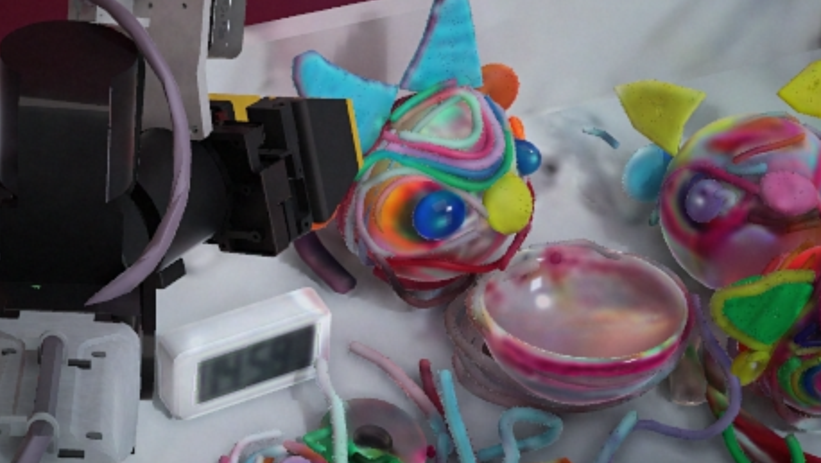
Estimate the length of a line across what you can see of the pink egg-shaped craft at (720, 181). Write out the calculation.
Actual size ≈ 9.1 cm
Edge pixels: (696, 279), (738, 114)
Apparent size = √((738 − 696)² + (279 − 114)²) = 170 px
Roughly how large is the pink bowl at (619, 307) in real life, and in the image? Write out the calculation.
Actual size ≈ 12.6 cm
Edge pixels: (445, 325), (693, 325)
Apparent size = 693 − 445 = 248 px
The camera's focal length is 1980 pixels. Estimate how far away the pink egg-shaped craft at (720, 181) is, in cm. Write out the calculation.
Distance from the camera = focal length × actual size / apparent size = 1980 × 9.1 / 170 = 106.0 cm
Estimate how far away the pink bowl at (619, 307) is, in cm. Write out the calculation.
Distance from the camera = focal length × actual size / apparent size = 1980 × 12.6 / 248 = 100.6 cm
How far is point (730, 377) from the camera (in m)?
0.981
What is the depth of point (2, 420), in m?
0.602
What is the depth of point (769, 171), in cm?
103.3
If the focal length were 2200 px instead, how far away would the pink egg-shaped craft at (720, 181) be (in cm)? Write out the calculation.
Distance from the camera = focal length × actual size / apparent size = 2200 × 9.1 / 170 = 117.8 cm
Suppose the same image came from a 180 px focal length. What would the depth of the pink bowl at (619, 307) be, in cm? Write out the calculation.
Distance from the camera = focal length × actual size / apparent size = 180 × 12.6 / 248 = 9.1 cm
